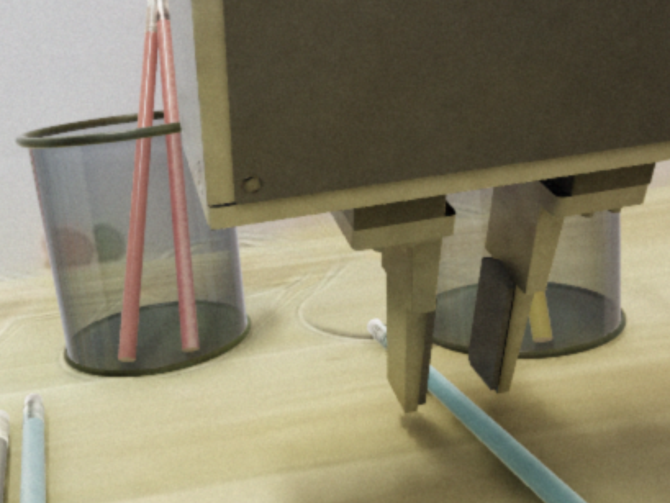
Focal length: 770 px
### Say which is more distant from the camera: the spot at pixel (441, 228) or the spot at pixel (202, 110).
The spot at pixel (441, 228)

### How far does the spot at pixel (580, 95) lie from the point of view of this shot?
Around 17.9 cm

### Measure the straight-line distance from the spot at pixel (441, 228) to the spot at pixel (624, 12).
Around 6.3 cm

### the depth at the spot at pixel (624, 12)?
Around 17.0 cm

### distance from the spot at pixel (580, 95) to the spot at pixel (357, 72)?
Around 5.5 cm

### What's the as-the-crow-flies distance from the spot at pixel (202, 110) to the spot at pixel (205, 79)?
Around 0.7 cm

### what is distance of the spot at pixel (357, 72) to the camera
Around 15.8 cm

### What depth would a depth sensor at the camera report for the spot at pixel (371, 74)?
Around 16.0 cm

